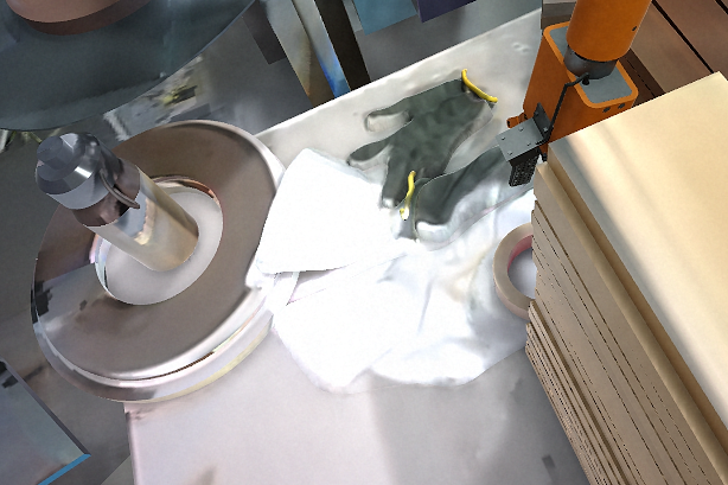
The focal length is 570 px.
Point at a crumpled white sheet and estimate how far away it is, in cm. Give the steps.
Pixel: (371, 325)
Endpoints: (403, 256), (464, 383)
Apparent size = √((464 − 403)² + (383 − 256)²) = 141 px
True size ≈ 17.0 cm
Distance = focal length × true size / apparent size = 570 × 17.0 / 141 = 68.7 cm
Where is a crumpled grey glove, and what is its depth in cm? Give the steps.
Pixel: (483, 185)
Endpoints: (448, 173), (475, 214)
Apparent size = √((475 − 448)² + (214 − 173)²) = 49 px
True size ≈ 6.4 cm
Distance = focal length × true size / apparent size = 570 × 6.4 / 49 = 74.4 cm
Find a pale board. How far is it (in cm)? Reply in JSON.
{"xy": [549, 273], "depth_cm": 38.3}
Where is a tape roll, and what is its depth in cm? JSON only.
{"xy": [516, 240], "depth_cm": 64.2}
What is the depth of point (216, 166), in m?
0.817
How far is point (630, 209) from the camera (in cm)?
27.2
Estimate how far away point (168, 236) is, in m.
0.742
